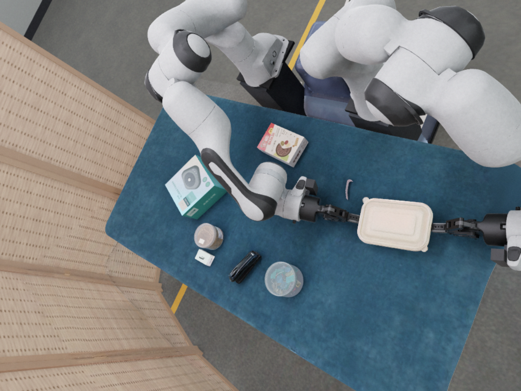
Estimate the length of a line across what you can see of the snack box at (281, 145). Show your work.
True size ~ 10.4 cm
Endpoints: (275, 158), (289, 130)
Size in the image = sqrt((289 - 275)**2 + (158 - 130)**2) = 31 px
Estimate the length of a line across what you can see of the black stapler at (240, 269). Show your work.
True size ~ 12.5 cm
Endpoints: (231, 281), (257, 252)
Size in the image = sqrt((257 - 231)**2 + (281 - 252)**2) = 39 px
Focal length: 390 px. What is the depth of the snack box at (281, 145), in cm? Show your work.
Depth = focal length * true size / size in the image = 390 * 10.4 / 31 = 130.8 cm
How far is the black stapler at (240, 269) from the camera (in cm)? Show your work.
Depth = focal length * true size / size in the image = 390 * 12.5 / 39 = 125.0 cm
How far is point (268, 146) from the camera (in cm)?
133.5
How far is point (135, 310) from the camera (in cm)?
199.4
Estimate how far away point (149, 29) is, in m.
1.016
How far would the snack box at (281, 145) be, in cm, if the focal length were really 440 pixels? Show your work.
Depth = focal length * true size / size in the image = 440 * 10.4 / 31 = 147.6 cm
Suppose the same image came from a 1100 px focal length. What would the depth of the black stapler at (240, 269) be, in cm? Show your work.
Depth = focal length * true size / size in the image = 1100 * 12.5 / 39 = 352.6 cm
